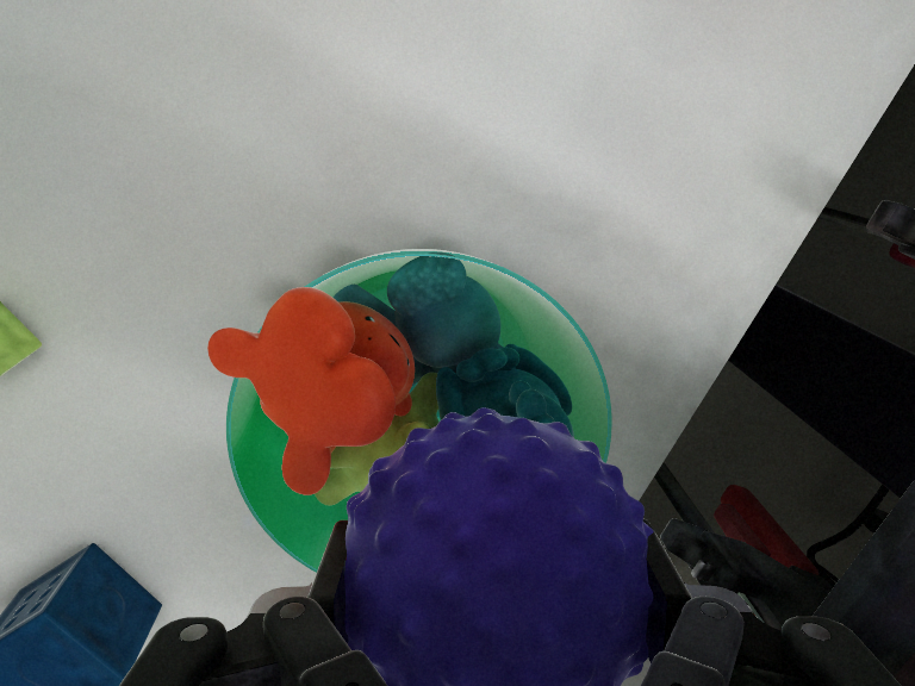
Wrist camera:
How far am I from the orange toy near column 336, row 394, measured at the fingertips?
(A) 0.007 m
(B) 0.015 m
(C) 0.067 m
(D) 0.032 m
(C) 0.067 m
